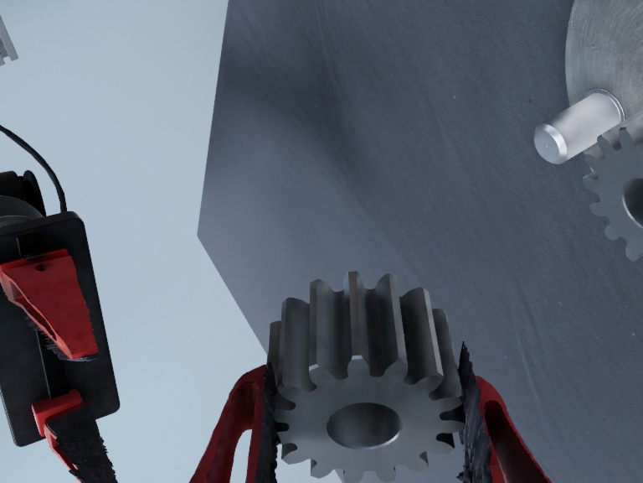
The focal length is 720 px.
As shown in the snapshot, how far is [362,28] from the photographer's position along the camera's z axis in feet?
1.197

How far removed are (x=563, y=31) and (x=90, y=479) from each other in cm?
24.9

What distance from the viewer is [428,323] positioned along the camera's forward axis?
149mm

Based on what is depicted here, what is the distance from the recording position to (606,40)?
22.0 cm

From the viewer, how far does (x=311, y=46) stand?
429 mm

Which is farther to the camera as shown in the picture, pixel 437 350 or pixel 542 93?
pixel 542 93

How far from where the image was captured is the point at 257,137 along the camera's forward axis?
615 mm

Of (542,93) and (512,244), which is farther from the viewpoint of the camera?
(512,244)

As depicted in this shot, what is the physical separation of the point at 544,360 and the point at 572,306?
2.22 inches

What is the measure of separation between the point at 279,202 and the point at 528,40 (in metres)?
0.411

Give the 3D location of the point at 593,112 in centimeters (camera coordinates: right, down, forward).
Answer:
(8.6, -4.1, 22.7)

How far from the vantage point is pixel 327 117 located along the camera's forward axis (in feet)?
1.511

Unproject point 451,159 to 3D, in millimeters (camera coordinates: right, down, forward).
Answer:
(64, -40, 352)

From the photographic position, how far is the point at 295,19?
0.430m

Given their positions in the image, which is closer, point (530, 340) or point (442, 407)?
point (442, 407)

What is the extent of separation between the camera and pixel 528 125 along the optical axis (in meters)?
0.287

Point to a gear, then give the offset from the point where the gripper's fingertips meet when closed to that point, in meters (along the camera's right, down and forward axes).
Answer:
(365, 357), offset (-0.001, -0.007, -0.024)

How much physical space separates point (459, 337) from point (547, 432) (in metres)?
0.077
